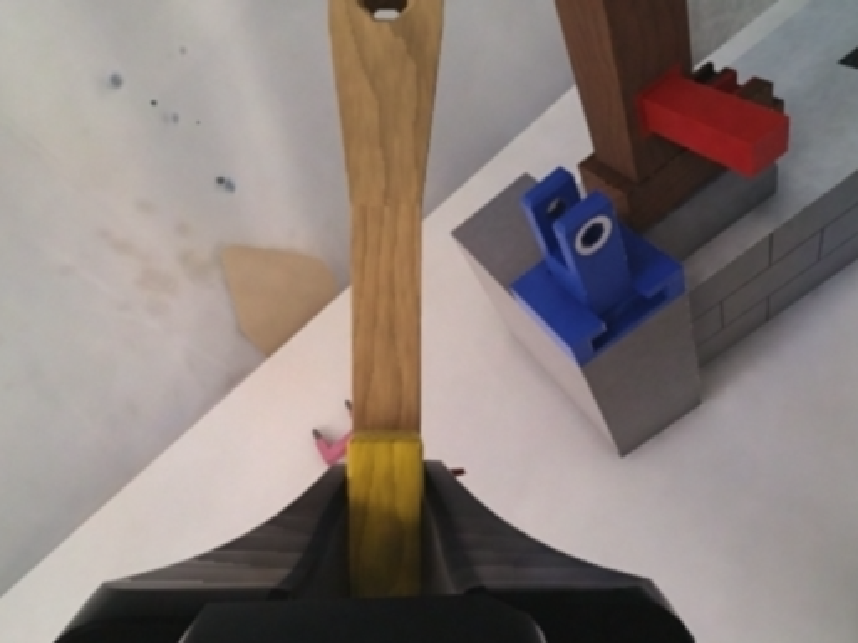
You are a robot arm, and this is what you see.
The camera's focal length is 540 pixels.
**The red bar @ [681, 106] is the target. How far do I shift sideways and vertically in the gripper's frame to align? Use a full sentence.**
It's 104 millimeters right and 99 millimeters up in the gripper's frame.

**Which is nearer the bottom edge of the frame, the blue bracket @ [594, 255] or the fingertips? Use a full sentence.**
The fingertips are nearer the bottom of the frame than the blue bracket @ [594, 255].

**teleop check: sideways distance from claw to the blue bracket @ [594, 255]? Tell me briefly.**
Probably 77 millimeters right.

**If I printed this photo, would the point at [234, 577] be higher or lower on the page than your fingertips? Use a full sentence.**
The point at [234, 577] is lower in the photo.

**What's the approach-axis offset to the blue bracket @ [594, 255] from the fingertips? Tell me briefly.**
Around 104 millimeters forward.

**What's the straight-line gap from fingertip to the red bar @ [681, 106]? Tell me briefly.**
180 millimeters from the fingertips.

